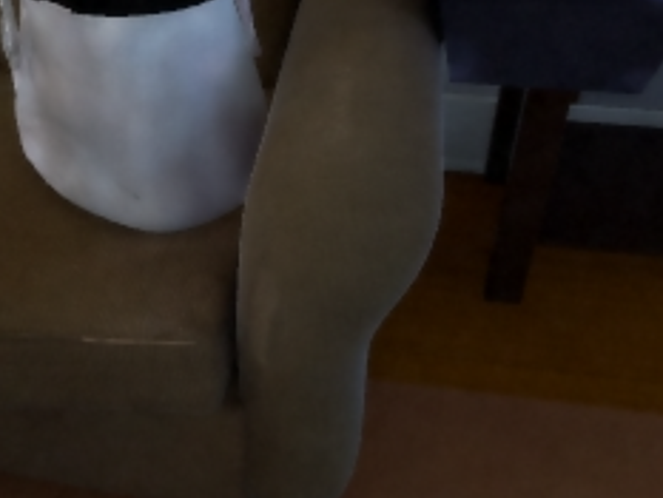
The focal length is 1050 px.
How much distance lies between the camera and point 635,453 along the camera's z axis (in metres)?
1.840

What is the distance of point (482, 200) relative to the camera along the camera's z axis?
7.452 ft

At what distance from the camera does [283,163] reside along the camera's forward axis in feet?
3.978

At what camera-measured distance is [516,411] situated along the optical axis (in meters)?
1.886

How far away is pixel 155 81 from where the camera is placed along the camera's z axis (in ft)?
4.218

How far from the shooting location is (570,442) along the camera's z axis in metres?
1.847

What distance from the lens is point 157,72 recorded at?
4.192 ft

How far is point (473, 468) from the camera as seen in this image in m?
1.797

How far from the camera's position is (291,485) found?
1.493 m
